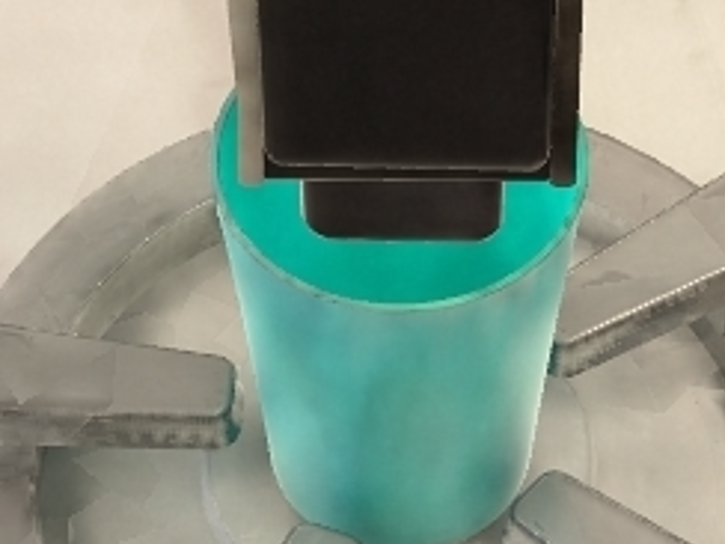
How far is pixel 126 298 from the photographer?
1.871 ft

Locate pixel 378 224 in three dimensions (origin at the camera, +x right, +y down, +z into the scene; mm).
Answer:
(2, -5, 419)

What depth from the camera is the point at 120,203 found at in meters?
0.570

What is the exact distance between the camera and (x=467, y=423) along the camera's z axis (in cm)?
50.4

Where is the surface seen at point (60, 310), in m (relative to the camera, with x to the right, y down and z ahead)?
(-0.044, 0.006, 0.559)

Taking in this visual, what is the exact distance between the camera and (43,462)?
0.555 meters

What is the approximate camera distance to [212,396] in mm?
534

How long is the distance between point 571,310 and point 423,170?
0.177m

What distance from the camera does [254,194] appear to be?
510mm

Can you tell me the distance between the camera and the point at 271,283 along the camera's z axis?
481 mm

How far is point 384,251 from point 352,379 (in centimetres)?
4.9

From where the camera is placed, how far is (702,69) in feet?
1.965

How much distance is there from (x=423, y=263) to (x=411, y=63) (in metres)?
0.185

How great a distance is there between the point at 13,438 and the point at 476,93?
193 millimetres

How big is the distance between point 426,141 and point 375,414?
0.141m

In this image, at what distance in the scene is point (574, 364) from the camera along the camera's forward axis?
1.779 feet

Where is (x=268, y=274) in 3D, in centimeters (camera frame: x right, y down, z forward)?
(-1.2, 0.0, 48.0)
